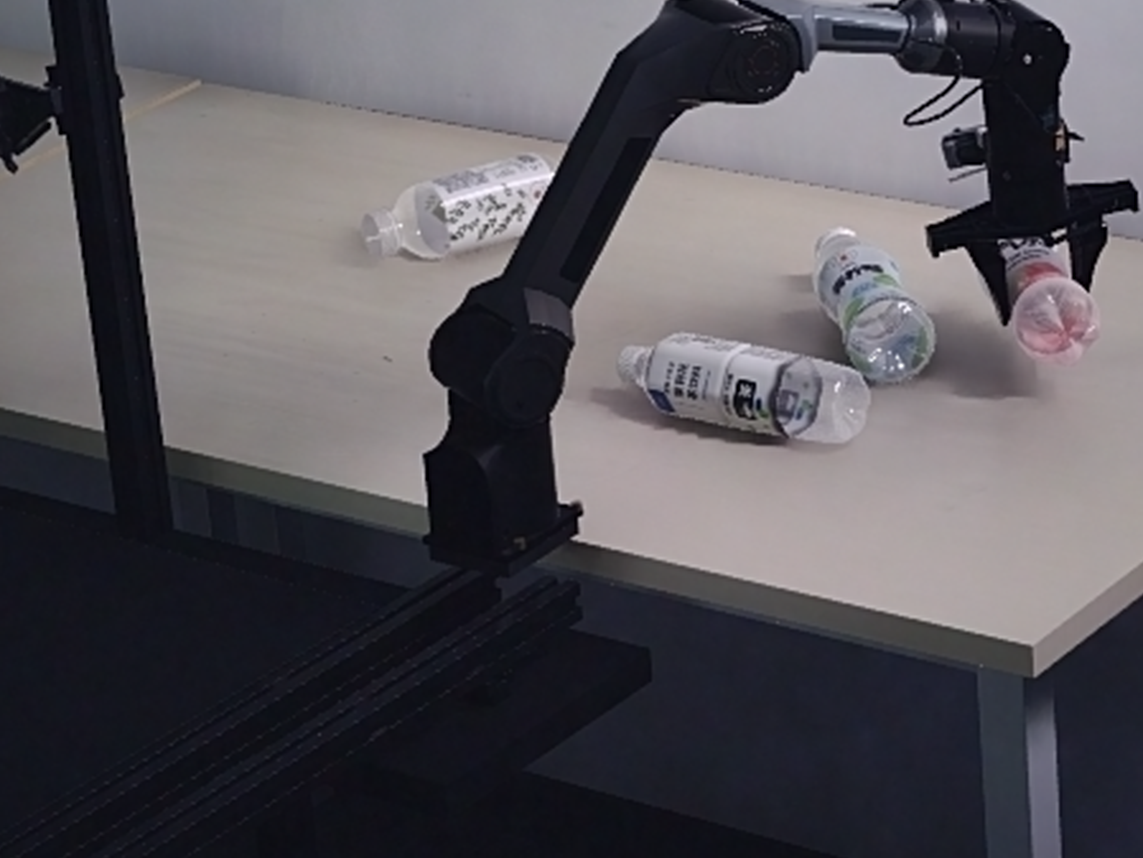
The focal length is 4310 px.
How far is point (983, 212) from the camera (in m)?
3.30
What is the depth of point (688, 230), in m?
3.74
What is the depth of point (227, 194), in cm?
391.3
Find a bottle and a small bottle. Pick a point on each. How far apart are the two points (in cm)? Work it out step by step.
Bottle: pixel (887, 347), depth ≈ 337.2 cm
Small bottle: pixel (467, 197), depth ≈ 369.9 cm
Gap across the image ≈ 36.6 cm
Depth gap = 369.9 - 337.2 = 32.7 cm
Total distance = √(gap across the image² + depth gap²) = √(36.6² + 32.7²) = 49.1 cm
